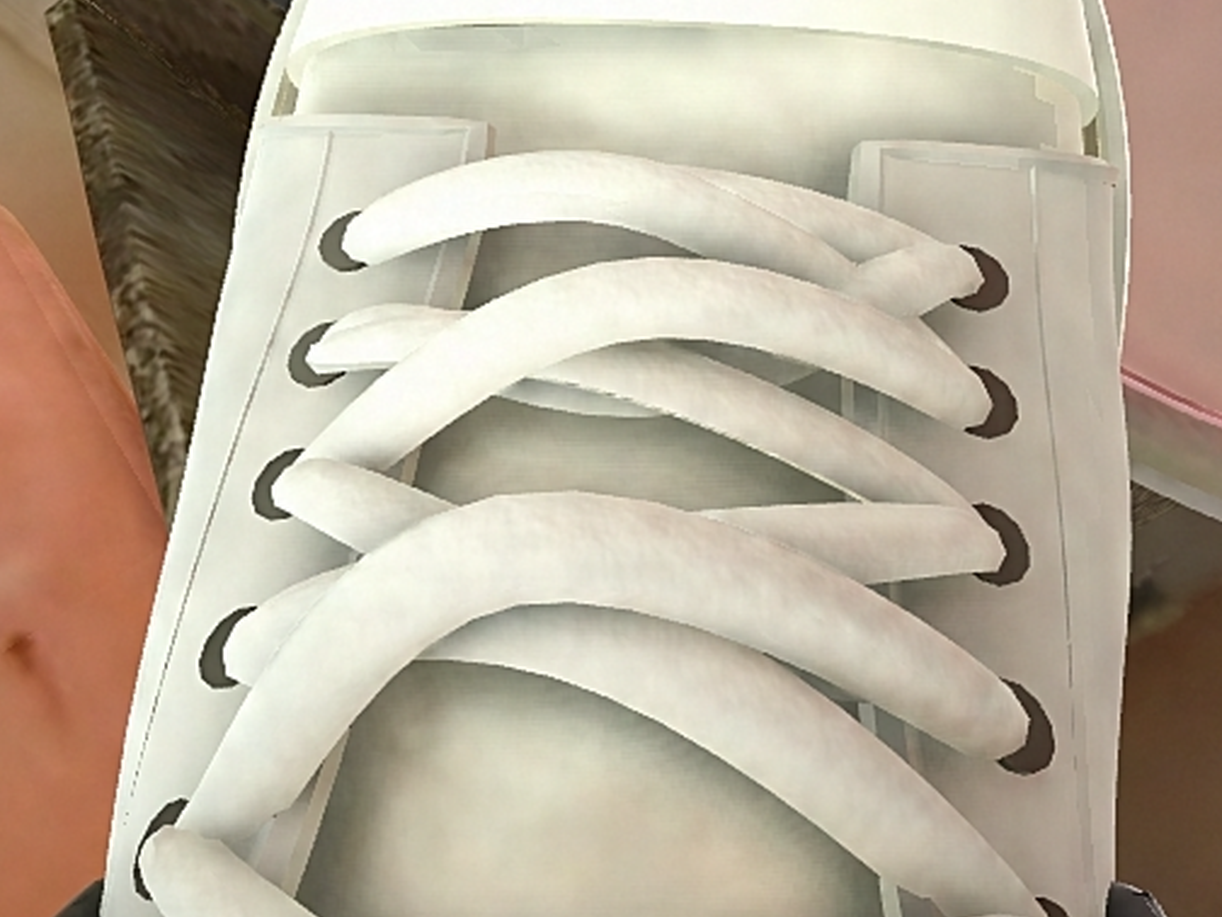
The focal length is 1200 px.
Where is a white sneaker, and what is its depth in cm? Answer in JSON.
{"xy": [503, 583], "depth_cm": 6.9}
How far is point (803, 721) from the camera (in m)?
0.071
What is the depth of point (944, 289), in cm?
9.9
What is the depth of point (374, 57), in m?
0.131
